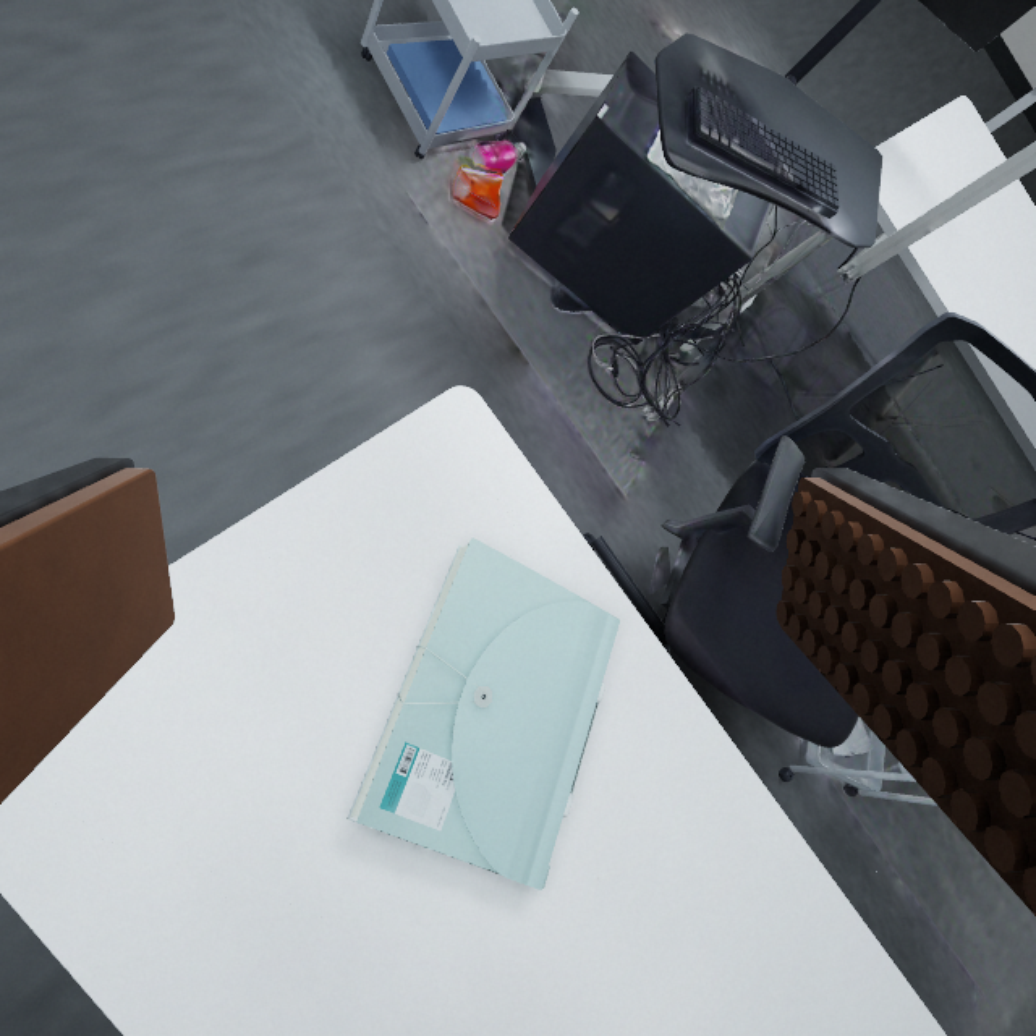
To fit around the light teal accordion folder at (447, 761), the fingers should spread 9.6 in.
